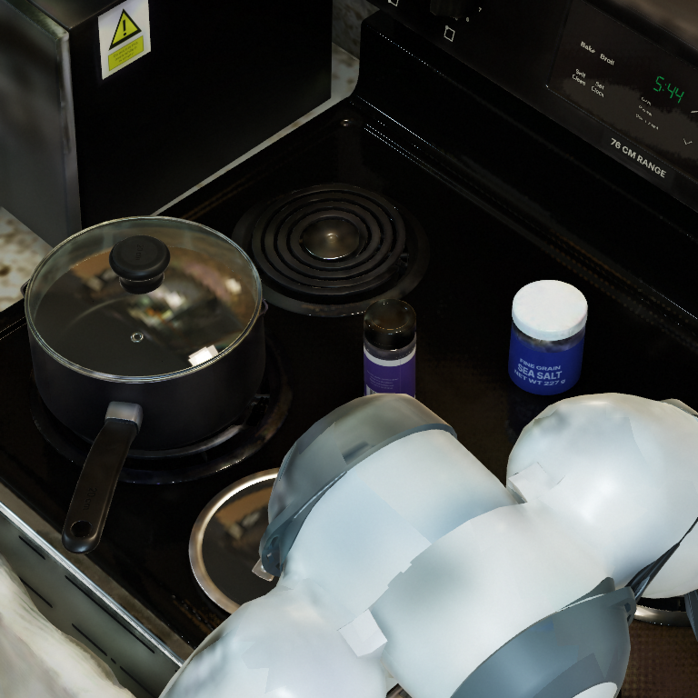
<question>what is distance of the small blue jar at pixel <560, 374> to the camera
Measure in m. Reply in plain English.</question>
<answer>I'd estimate 2.26 metres.</answer>
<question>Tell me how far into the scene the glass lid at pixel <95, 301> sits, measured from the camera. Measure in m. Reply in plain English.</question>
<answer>The depth is 2.18 metres.</answer>
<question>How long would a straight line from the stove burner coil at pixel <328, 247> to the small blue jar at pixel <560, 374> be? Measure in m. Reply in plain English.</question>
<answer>0.27 metres</answer>
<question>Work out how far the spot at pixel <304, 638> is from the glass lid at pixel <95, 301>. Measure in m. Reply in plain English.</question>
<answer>Roughly 0.93 metres in a straight line.</answer>
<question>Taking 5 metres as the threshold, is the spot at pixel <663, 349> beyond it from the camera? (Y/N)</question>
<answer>N</answer>
